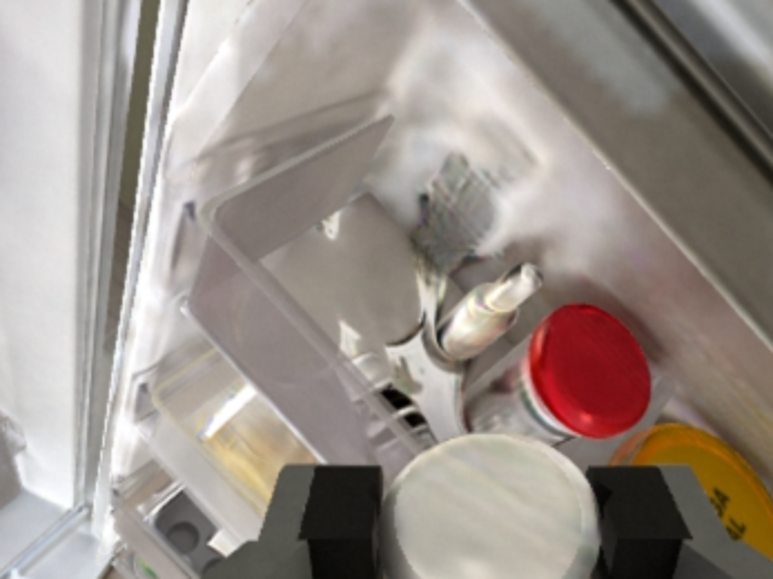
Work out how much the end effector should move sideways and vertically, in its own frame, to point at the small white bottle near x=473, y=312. 0.4 in right, 2.0 in down.
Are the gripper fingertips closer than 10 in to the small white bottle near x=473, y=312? Yes.
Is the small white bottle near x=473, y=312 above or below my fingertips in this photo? Above.
